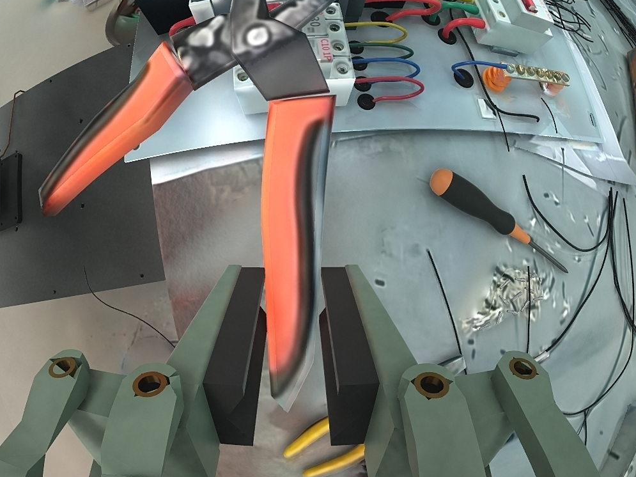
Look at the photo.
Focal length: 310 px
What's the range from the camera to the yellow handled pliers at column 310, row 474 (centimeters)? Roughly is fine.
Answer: 22 cm
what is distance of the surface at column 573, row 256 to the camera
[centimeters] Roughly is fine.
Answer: 26 cm
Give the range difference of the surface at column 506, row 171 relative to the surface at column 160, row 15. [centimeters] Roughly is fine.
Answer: 6 cm
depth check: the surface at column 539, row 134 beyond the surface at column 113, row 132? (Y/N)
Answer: Y
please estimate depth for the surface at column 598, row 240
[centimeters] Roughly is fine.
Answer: 26 cm
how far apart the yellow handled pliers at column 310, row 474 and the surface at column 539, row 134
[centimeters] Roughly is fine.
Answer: 38 cm
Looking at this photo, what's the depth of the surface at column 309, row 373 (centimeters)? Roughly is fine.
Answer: 23 cm
